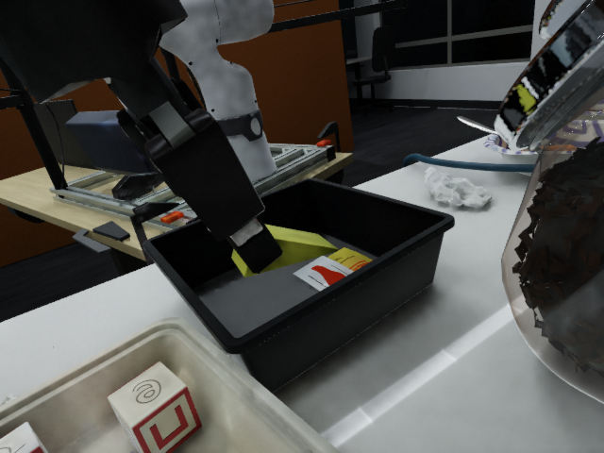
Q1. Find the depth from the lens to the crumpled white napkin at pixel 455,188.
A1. 0.397 meters

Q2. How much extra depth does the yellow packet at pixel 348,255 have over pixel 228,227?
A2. 0.151 meters

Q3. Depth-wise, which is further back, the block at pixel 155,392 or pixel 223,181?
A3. the block at pixel 155,392

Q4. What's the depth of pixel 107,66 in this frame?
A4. 0.142 meters

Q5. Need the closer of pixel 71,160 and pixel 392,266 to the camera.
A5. pixel 392,266

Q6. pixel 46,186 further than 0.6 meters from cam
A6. yes

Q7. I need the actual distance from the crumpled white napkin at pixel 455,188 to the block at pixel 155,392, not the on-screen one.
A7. 0.334 meters

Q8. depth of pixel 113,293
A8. 0.348 meters

